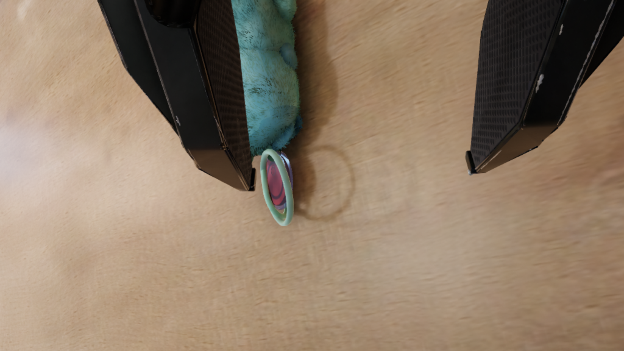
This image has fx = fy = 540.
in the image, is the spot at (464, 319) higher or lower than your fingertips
lower
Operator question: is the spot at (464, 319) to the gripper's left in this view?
no
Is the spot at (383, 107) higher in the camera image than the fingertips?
yes
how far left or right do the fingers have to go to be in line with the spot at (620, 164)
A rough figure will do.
9 centimeters to the right
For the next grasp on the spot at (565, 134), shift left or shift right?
right
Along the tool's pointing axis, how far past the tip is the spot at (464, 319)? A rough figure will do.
11 centimeters
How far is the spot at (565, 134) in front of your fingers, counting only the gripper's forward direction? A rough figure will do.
5 centimeters
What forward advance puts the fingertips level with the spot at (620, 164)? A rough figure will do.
5 centimeters
